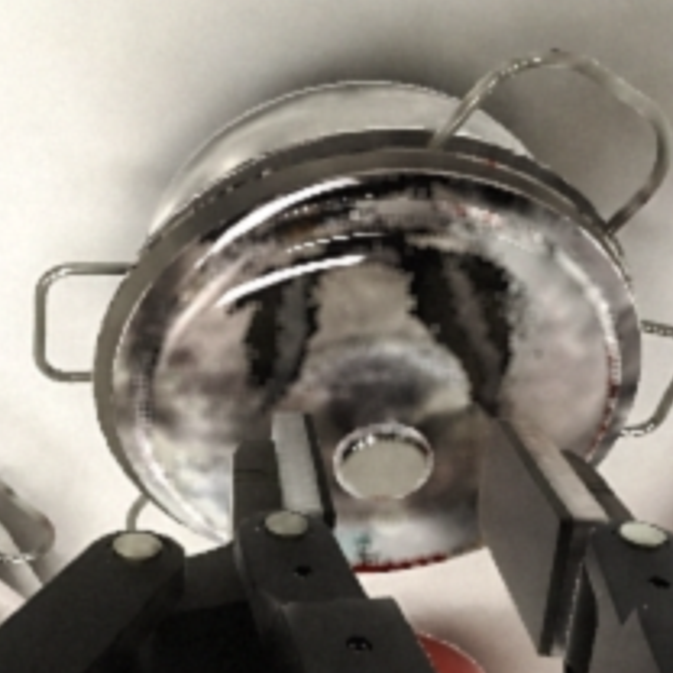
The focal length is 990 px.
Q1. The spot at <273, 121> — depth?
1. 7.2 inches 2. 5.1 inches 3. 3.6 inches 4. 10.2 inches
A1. 1. 7.2 inches

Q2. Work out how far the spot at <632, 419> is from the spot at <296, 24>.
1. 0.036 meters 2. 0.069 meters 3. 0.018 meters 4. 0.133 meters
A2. 4. 0.133 meters

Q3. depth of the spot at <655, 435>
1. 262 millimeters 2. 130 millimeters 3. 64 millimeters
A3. 1. 262 millimeters

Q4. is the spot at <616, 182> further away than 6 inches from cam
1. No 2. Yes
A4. 2. Yes

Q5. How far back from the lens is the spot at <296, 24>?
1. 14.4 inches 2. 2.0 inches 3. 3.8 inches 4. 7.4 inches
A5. 4. 7.4 inches

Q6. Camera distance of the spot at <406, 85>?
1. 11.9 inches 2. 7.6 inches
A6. 2. 7.6 inches

